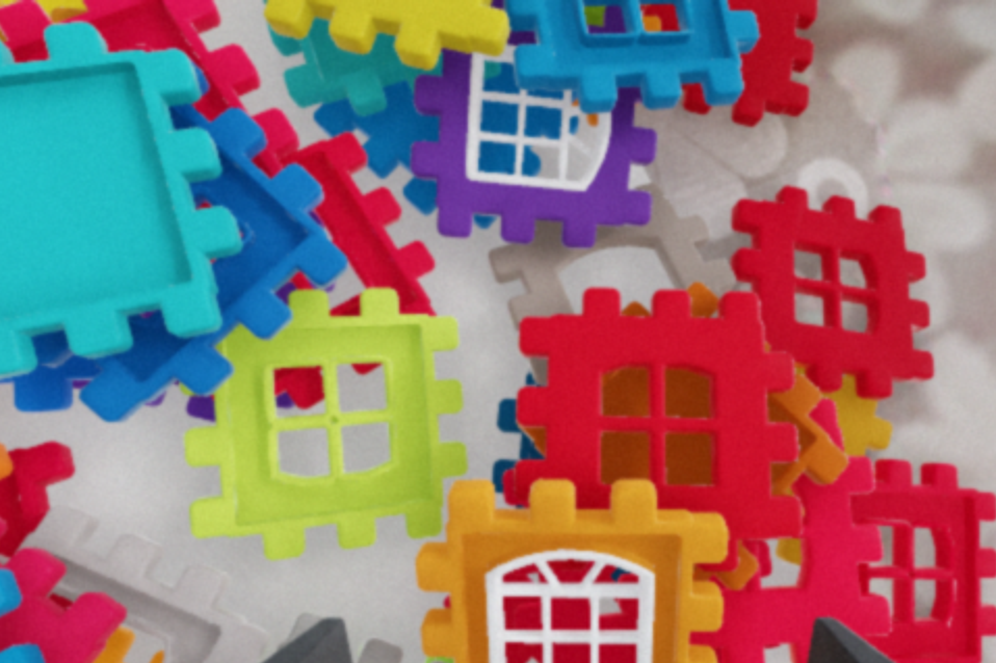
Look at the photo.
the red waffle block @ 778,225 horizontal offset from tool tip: right 51 millimeters
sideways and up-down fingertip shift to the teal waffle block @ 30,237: left 91 millimeters and up 61 millimeters
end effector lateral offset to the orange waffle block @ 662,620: right 16 millimeters
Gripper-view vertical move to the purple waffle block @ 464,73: up
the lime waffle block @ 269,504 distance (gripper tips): 73 millimeters
